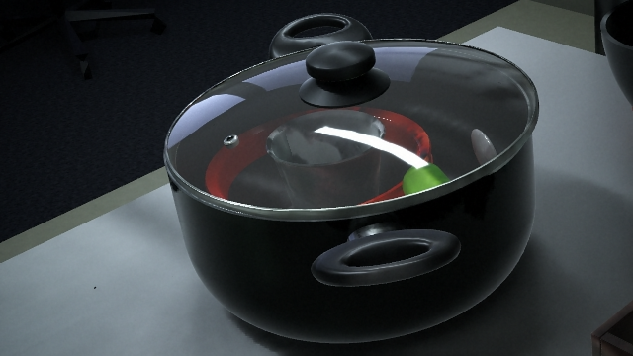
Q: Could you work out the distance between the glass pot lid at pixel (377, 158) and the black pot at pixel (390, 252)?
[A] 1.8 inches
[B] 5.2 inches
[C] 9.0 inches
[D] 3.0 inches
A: D
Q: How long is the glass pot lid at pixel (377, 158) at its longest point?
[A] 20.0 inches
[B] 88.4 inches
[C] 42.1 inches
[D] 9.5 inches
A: D
